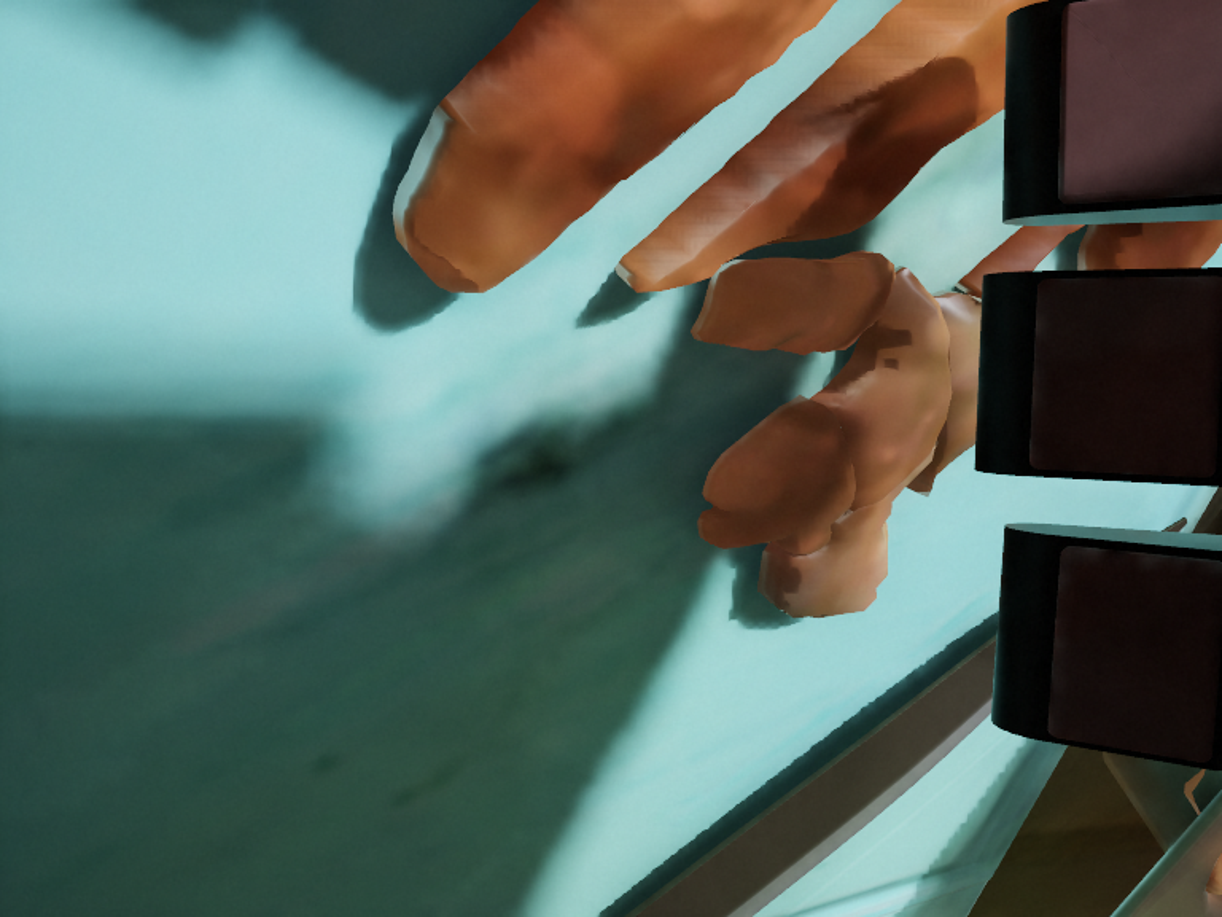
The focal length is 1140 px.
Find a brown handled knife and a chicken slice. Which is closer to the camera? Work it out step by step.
Brown handled knife: pixel (732, 892), depth ≈ 27.7 cm
Chicken slice: pixel (611, 97), depth ≈ 13.4 cm
Depths: 13.4 < 27.7
Answer: chicken slice
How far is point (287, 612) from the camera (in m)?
0.181
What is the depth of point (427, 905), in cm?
24.1
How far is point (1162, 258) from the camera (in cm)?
20.9
